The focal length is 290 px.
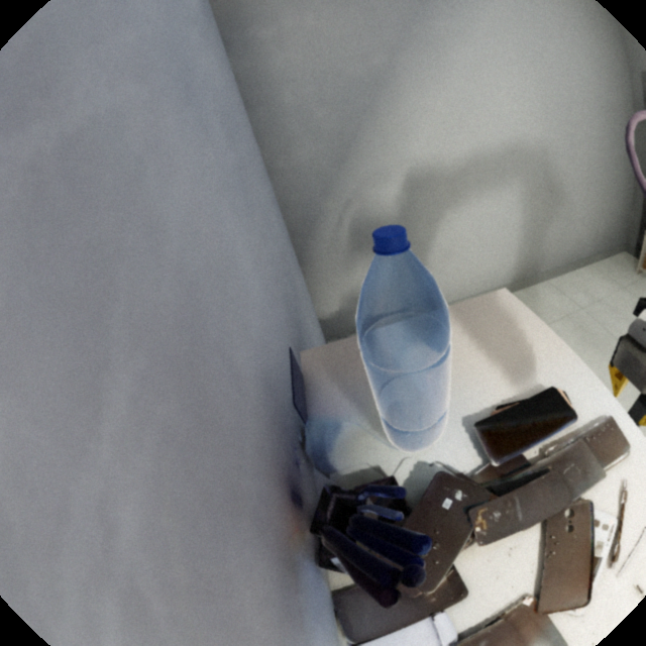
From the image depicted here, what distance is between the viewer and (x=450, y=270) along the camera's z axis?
1.562 metres

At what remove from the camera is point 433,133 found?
1.120m

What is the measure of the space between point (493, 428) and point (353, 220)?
118.6 cm

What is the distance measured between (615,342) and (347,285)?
5.460 ft

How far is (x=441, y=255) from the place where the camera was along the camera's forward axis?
1.504 metres

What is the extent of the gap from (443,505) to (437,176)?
141.8 centimetres

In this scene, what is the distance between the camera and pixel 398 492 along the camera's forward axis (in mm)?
217

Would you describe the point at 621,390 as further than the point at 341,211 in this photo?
No

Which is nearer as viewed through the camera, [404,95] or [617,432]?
[617,432]

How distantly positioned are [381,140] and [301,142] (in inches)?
14.28

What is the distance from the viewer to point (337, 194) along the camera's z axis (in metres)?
1.260

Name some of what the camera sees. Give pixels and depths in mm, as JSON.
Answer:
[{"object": "grey-brown phone", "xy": [598, 438], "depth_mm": 271}, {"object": "dark flat phone panel", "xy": [552, 497], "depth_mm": 240}, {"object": "dark phone back cover", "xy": [559, 552], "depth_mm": 189}, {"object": "blue plastic bottle", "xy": [403, 328], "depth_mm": 247}]

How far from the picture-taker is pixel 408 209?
4.383 feet

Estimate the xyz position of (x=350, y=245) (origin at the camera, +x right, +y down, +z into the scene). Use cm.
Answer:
(13.8, -38.5, 141.5)

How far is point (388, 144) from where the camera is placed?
3.753 feet

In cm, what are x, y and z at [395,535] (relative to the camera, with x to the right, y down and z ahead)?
(5.6, 16.5, 18.0)

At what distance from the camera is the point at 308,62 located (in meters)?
0.888

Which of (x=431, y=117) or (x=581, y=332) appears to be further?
(x=581, y=332)
